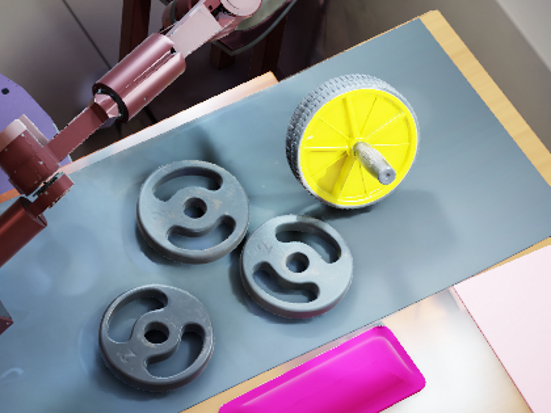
> is the ab roller thinner than 13 cm across
True or false?
false
> depth of the ab roller
~263 cm
> Please work out how wide the grey weight plate at pixel [339, 272] is.
~14 cm
> How far is the ab roller at pixel [349, 127] located from the grey weight plate at pixel [339, 272]?
~18 cm
> Depth estimate for the grey weight plate at pixel [339, 272], please.
~263 cm
